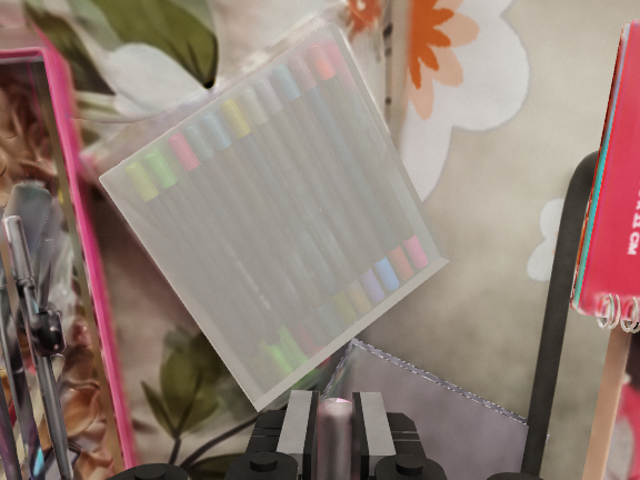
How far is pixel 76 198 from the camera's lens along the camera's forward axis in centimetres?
33.7

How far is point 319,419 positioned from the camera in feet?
0.490

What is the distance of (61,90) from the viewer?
0.354 meters

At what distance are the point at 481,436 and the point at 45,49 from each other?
36.7 cm

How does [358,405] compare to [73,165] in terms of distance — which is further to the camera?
[73,165]

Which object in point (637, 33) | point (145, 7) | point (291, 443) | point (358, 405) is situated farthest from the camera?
point (145, 7)

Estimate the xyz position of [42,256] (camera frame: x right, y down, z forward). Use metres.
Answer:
(-0.153, 0.009, 0.351)

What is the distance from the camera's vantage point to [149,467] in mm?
105

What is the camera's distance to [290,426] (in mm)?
129

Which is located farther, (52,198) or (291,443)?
(52,198)

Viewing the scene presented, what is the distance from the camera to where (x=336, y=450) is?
0.148 meters

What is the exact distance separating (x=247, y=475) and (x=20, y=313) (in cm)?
29.8

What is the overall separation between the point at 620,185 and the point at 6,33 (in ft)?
1.037

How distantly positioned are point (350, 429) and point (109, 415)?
0.888ft

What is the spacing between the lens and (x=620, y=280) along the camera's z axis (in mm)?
200

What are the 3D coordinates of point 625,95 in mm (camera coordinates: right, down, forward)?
(95, -45, 193)

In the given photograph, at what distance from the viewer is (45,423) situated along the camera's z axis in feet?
1.209

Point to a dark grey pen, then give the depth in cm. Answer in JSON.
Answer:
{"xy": [30, 436], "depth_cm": 35.9}
